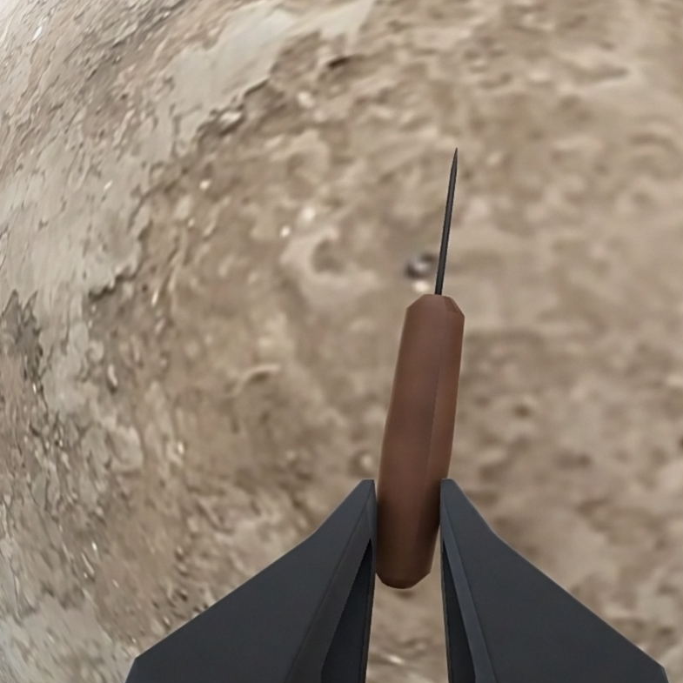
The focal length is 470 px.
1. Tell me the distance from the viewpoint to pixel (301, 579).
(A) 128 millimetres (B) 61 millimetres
(B)
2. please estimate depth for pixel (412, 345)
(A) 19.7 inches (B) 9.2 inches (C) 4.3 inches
(C)
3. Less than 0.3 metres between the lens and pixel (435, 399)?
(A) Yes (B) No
(A)
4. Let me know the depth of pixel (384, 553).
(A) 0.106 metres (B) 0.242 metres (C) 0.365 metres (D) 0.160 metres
(A)
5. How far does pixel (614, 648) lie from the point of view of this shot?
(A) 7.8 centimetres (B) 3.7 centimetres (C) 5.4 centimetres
(B)
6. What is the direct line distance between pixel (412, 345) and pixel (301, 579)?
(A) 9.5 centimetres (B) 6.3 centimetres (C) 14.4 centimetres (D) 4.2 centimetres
(B)
